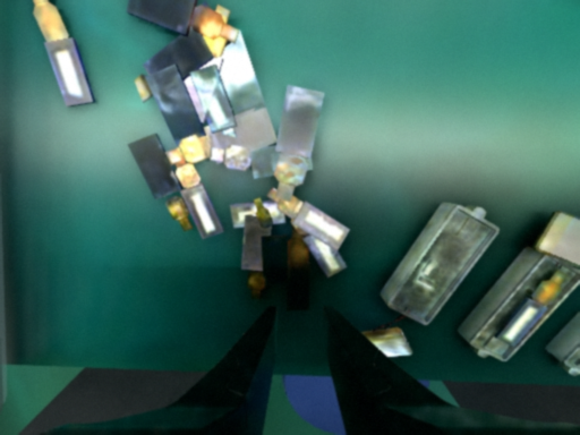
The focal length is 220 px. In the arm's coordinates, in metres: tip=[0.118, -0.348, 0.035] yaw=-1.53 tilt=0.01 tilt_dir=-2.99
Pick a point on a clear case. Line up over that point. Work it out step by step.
Clear case: pixel (443, 259)
Spot straight below the gripper: (298, 298)
Gap right in the image ≈ 0.069 m
Gap up in the image ≈ 0.024 m
Image right, in the arm's axes = (cos(yaw), sin(yaw)) = (cos(-1.53), sin(-1.53)) = (0.041, -0.999)
Image up, in the arm's axes = (-sin(yaw), cos(yaw)) = (0.999, 0.041)
Move = gap right × image right + gap up × image up = 0.069 × (0.041, -0.999) + 0.024 × (0.999, 0.041) = (0.027, -0.068) m
New position = tip + move = (0.118, -0.348) + (0.027, -0.068) = (0.145, -0.416) m
Distance to move = √(0.027² + (-0.068)²) = 0.073 m
Lined up before the move (within 0.02 m)? 0.073 ≥ 0.02, so no
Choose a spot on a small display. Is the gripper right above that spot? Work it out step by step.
Small display: pixel (301, 276)
Spot straight below the gripper: (298, 298)
Gap right in the image ≈ 0.001 m
Gap up in the image ≈ 0.012 m
Image right, in the arm's axes = (cos(yaw), sin(yaw)) = (cos(-1.53), sin(-1.53)) = (0.041, -0.999)
Image up, in the arm's axes = (-sin(yaw), cos(yaw)) = (0.999, 0.041)
Move = gap right × image right + gap up × image up = 0.001 × (0.041, -0.999) + 0.012 × (0.999, 0.041) = (0.012, -0.001) m
New position = tip + move = (0.118, -0.348) + (0.012, -0.001) = (0.130, -0.349) m
Distance to move = √(0.012² + (-0.001)²) = 0.012 m
Lined up (within 0.02 m)? 0.012 < 0.02, so yes
